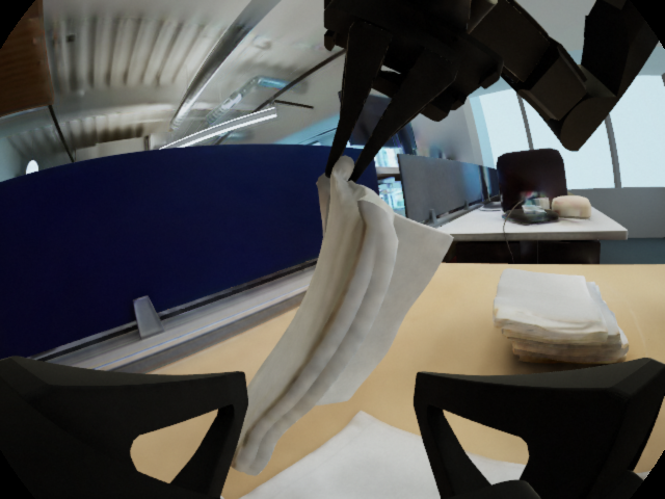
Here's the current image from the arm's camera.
Are the camera and the black pouch near <552, 215> separated by more than 57 centimetres?
Yes.

Please tell me the depth of the beige rounded block near <576, 208> as seen from the camera. Use centimeters.
Approx. 72.2 centimetres.

Which object, the point at <213, 278> or the point at <213, 364>, has more distance to the camera?
The point at <213, 278>.

From the camera's point of view, is the point at <480, 331> or the point at <239, 344> farther away?
The point at <239, 344>.

How far into the scene is the point at <491, 251>, counting from the camera? Use centimeters.
Approx. 108.8 centimetres.

For this image, is the point at <369, 2> less than 5 centimetres away from the camera?
No.

